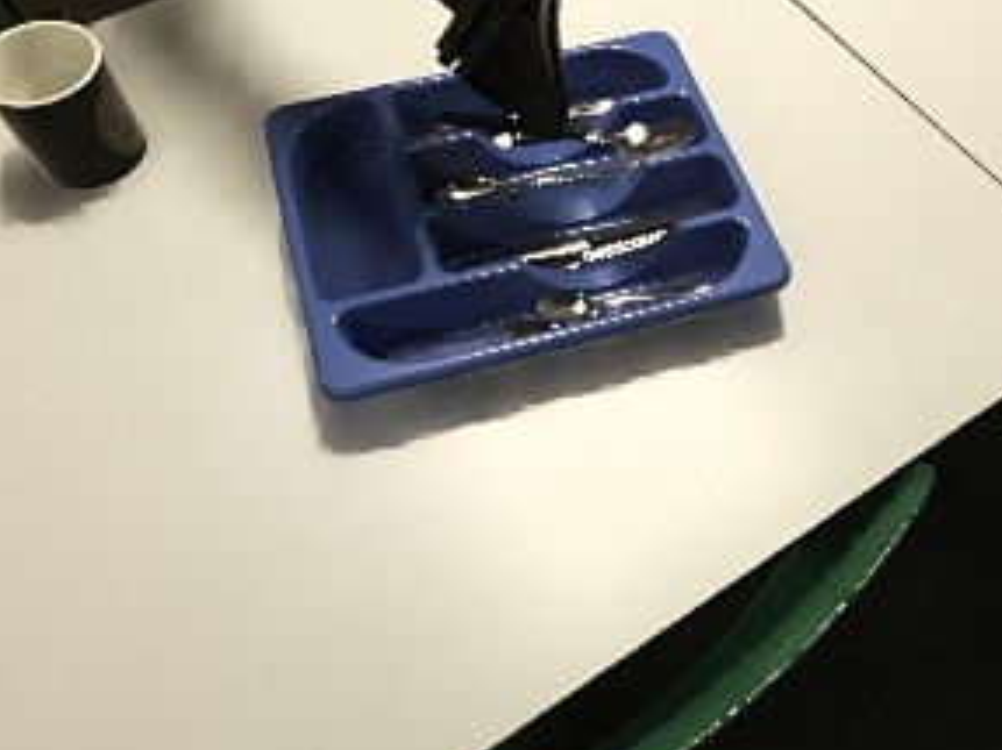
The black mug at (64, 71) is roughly 0.087 metres across.
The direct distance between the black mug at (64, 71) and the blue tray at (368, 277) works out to 0.307 metres.
